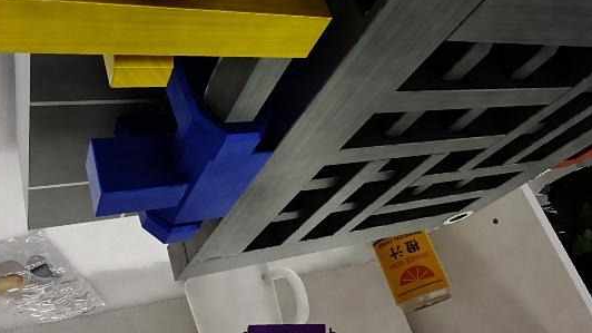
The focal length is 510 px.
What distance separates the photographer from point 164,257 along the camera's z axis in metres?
0.412

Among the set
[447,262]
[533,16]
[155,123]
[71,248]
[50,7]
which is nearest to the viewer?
[50,7]

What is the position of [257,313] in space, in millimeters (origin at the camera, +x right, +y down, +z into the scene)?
(-36, 136, 468)

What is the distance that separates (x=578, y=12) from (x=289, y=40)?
0.062 m

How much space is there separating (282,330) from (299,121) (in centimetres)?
4.5

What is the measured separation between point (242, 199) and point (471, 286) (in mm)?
579

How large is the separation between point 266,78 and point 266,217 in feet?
0.237

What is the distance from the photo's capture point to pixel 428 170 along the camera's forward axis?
0.174 meters

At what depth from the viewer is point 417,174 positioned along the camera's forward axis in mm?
167

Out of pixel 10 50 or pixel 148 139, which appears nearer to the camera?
pixel 10 50

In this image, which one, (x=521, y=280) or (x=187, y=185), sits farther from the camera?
(x=521, y=280)

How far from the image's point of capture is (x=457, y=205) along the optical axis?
240mm

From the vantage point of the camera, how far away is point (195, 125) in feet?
0.326

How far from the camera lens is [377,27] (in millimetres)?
85

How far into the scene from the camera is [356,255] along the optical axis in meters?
0.671

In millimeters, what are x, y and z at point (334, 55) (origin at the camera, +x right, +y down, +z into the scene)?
(7, -20, 92)

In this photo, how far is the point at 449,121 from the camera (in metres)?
0.149
